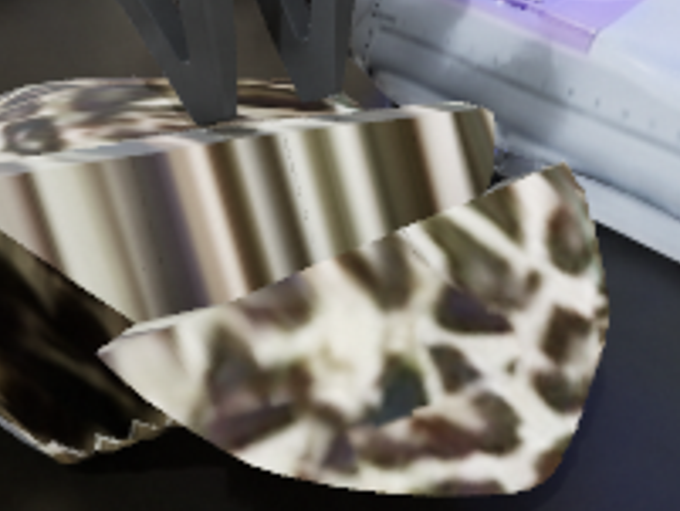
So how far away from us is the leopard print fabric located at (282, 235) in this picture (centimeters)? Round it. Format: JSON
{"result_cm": 24}
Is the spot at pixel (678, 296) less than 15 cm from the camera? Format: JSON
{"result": false}
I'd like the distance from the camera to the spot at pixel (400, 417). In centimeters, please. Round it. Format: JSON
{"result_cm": 22}
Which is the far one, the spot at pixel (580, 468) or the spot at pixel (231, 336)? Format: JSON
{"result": "spot at pixel (580, 468)"}
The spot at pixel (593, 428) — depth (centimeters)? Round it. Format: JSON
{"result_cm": 30}
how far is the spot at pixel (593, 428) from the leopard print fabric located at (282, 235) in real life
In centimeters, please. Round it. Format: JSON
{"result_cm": 11}
